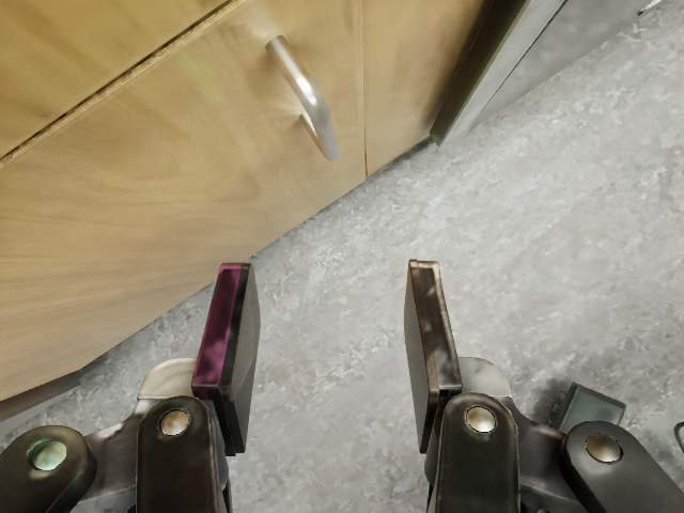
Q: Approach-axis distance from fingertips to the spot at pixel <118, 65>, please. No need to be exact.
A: 5 cm more.
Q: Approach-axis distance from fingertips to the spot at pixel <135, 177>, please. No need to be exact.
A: 10 cm more.
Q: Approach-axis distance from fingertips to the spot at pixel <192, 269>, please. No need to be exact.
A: 31 cm more.
